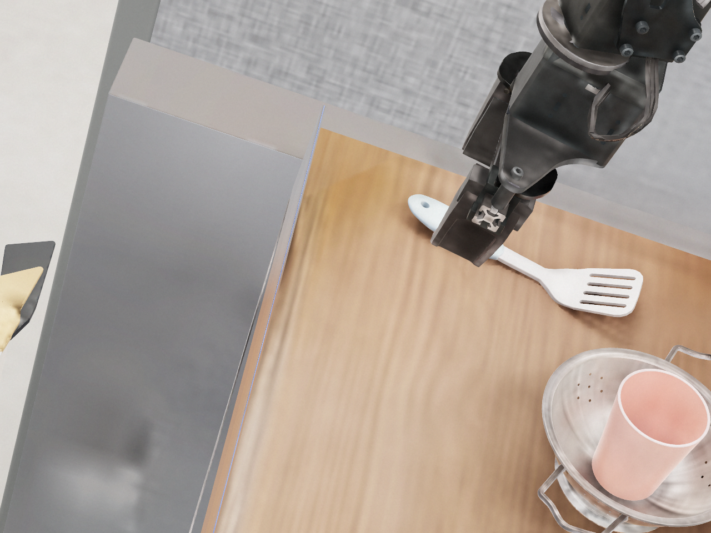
<question>what is distance of point <461, 323> to the camera
I need it in centimetres.</question>
<answer>85.4cm</answer>
<question>Depth reading at the white spatula at <572, 290> in centimetres?</question>
<answer>88.5cm</answer>
<question>what is distance between point <399, 467> and the pink tumbler at <671, 428>
I need it in centimetres.</question>
<answer>12.7cm</answer>
<question>From this vantage point, how far off is the pink tumbler at <671, 428> in centimetres?</question>
<answer>80.5cm</answer>
<question>Is the gap between the camera and point <598, 83> smaller than 90cm? Yes or no?</question>
<answer>Yes</answer>
